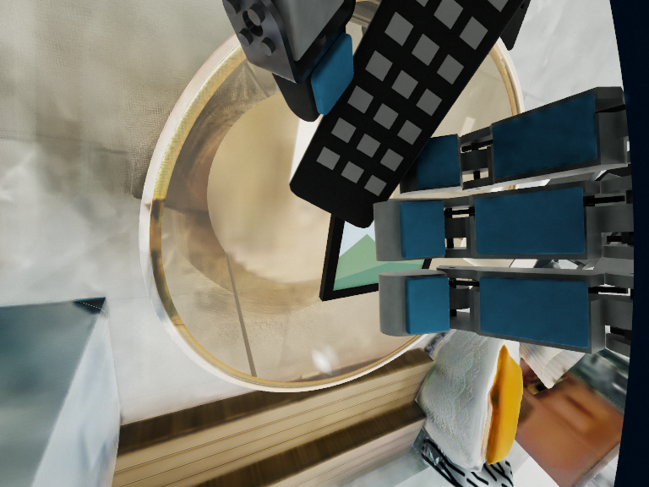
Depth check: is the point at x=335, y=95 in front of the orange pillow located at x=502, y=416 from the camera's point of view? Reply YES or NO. YES
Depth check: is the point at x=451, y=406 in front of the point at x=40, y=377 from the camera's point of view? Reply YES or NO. NO
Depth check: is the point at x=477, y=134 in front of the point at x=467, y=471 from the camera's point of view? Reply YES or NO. YES
